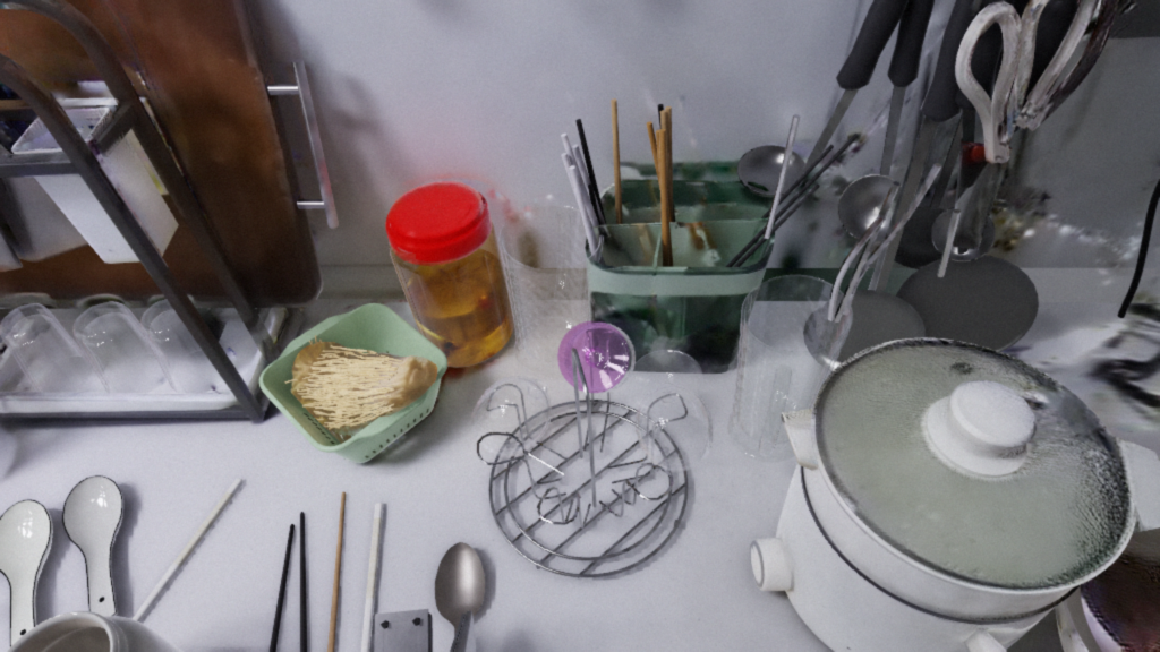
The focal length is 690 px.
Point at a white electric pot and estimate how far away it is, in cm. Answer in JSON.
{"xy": [838, 623], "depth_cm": 43.4}
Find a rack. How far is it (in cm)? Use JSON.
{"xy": [71, 164], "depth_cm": 42.2}
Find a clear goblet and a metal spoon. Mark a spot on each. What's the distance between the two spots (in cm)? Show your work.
Clear goblet: at (671, 445), depth ≈ 49.9 cm
Metal spoon: at (461, 581), depth ≈ 51.1 cm
Gap across the image ≈ 18.4 cm
Depth gap = 51.1 - 49.9 = 1.2 cm
Straight-line distance = √(gap across the image² + depth gap²) = √(18.4² + 1.2²) = 18.4 cm
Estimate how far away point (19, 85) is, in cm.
38.3
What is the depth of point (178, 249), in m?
0.594
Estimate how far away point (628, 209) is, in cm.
58.6
